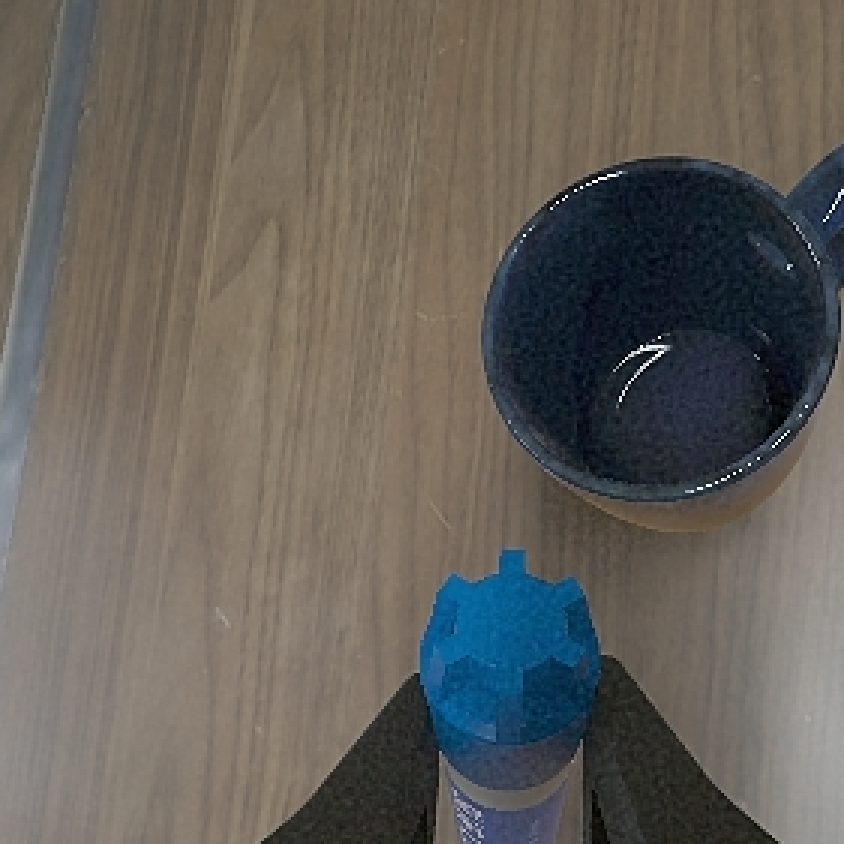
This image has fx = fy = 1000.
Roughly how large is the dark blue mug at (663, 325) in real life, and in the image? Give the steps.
True size: about 8.6 cm
Edges: (595, 503), (726, 165)
Size in pixels = sqrt((726 - 595)^2 + (503 - 165)^2) = 362 px
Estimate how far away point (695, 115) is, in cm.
35.2
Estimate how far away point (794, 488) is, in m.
0.32
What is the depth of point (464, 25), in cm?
37.9
